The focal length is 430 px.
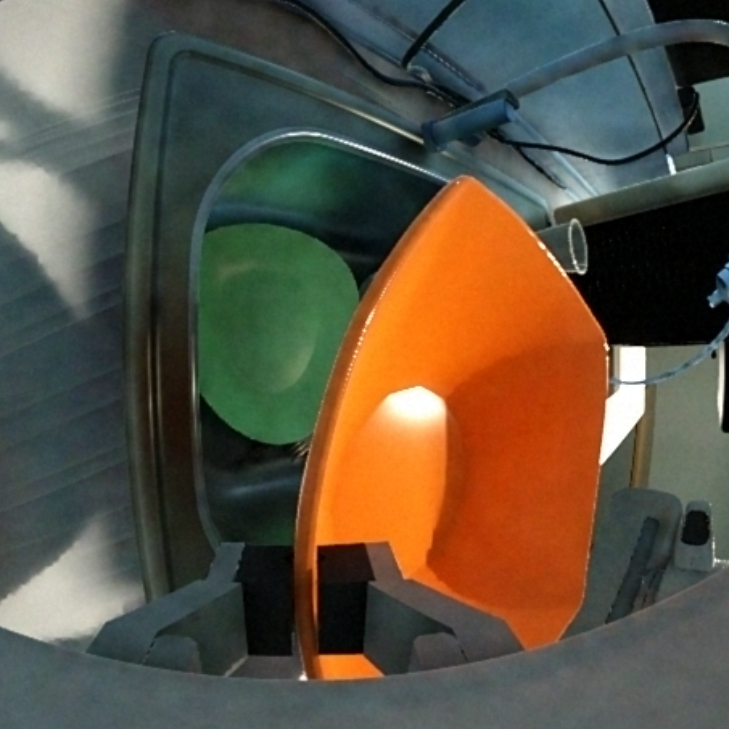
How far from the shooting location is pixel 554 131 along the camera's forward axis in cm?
50.4

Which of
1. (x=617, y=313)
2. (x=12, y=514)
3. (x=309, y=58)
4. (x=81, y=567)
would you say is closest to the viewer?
(x=12, y=514)

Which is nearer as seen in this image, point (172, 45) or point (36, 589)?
point (36, 589)

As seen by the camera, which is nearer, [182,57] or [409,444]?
[409,444]

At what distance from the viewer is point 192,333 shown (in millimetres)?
223

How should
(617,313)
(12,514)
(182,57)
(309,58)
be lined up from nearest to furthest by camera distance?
(12,514)
(182,57)
(309,58)
(617,313)

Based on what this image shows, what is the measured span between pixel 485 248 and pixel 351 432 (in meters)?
0.08

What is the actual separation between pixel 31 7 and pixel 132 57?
7.4cm

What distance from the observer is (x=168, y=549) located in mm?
214

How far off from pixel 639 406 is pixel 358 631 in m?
1.52

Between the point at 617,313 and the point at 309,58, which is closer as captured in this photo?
the point at 309,58

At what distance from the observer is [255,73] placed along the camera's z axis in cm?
23.6

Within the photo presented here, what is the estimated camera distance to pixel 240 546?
77mm

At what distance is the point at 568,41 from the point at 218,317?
45.0 centimetres

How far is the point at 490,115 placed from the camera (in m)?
0.32

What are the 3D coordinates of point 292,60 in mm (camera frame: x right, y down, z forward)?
(-48, -222, 260)

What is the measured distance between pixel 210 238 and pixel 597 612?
0.47 m

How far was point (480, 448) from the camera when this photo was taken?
207mm

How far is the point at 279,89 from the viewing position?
25.3 cm

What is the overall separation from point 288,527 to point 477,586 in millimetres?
241

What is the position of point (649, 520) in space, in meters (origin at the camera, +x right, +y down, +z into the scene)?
(0.244, 0.138, 0.303)

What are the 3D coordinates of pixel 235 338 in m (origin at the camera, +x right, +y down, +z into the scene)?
(-0.128, -0.025, 0.419)

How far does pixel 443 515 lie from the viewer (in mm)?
195
